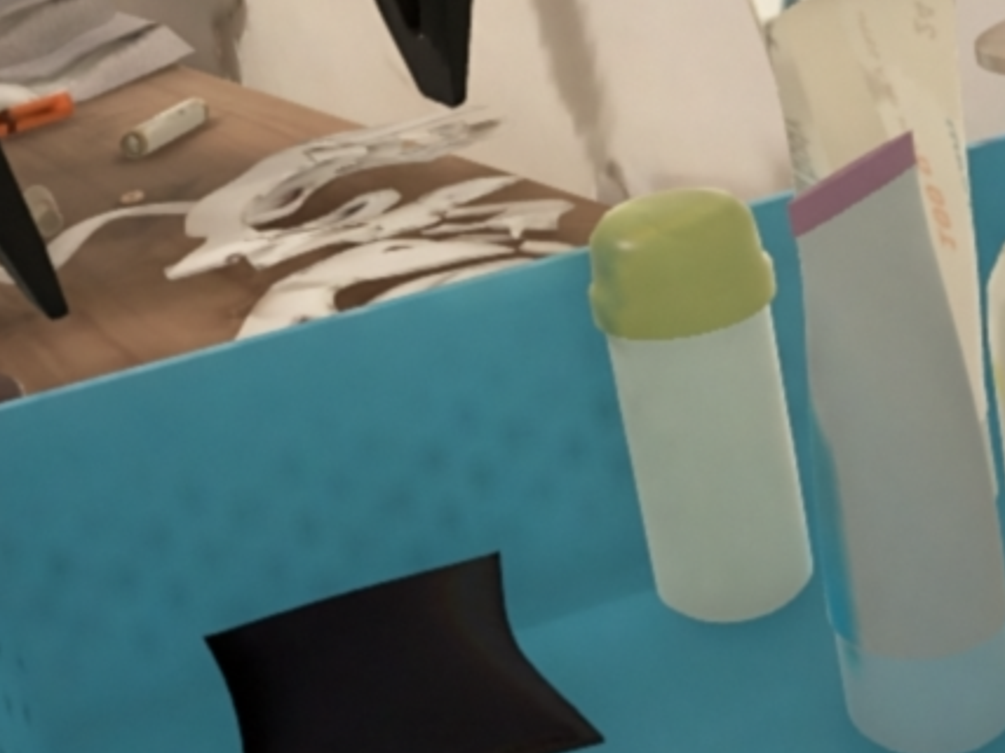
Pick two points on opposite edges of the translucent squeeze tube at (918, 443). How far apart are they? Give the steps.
Actual size ≈ 3.1 cm
Edges: (812, 459), (981, 435)
Size in the image = √((981 - 812)² + (459 - 435)²) = 171 px
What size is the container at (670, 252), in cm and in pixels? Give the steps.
Actual size ≈ 9.4 cm
Edges: (665, 190), (737, 621)
Size in the image = √((737 - 665)² + (621 - 190)²) = 437 px
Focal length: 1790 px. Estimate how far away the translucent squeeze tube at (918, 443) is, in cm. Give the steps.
Depth = focal length × actual size / size in the image = 1790 × 3.1 / 171 = 32.5 cm
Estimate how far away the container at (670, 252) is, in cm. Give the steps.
Depth = focal length × actual size / size in the image = 1790 × 9.4 / 437 = 38.5 cm
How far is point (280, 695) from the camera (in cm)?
34.5
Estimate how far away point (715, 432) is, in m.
0.369
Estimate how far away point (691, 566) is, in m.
0.381
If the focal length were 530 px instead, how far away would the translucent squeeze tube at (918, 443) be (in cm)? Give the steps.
Depth = focal length × actual size / size in the image = 530 × 3.1 / 171 = 9.6 cm
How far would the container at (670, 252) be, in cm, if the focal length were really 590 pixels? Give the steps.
Depth = focal length × actual size / size in the image = 590 × 9.4 / 437 = 12.7 cm
